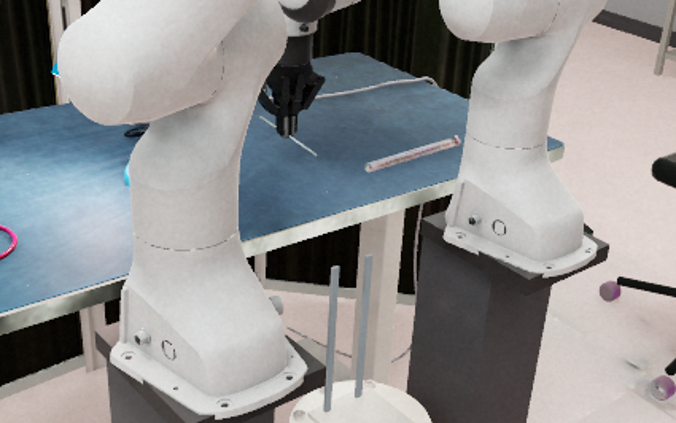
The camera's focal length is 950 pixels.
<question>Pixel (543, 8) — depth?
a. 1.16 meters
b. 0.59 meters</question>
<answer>a</answer>
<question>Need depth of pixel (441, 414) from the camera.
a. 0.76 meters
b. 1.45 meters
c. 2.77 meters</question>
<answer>b</answer>
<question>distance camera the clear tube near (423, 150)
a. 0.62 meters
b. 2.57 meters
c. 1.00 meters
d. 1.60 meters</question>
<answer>d</answer>
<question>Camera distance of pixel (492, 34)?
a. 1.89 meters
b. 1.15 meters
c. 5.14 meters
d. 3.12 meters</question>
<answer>b</answer>
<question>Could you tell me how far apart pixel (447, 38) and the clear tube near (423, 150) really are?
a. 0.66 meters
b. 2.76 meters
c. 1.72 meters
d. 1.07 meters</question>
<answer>a</answer>
